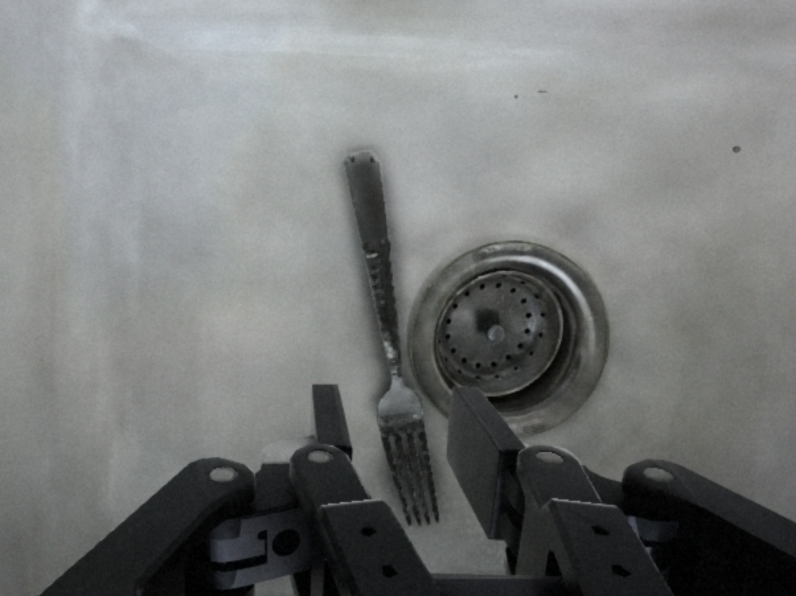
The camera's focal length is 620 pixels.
In the wrist camera view, aligning the jaws with the spot at [472, 142] takes a move of 7.7 cm right and 7.2 cm up.
Looking through the wrist camera, the vertical separation between the gripper's forward line and the fork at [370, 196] is 4.4 cm up.
From the wrist cam's viewpoint, getting the tool on the spot at [127, 453] means going down.
From the hand's current position, the sink strainer is to the right.
To line the gripper up with the spot at [127, 453], it needs to move 11.6 cm left.
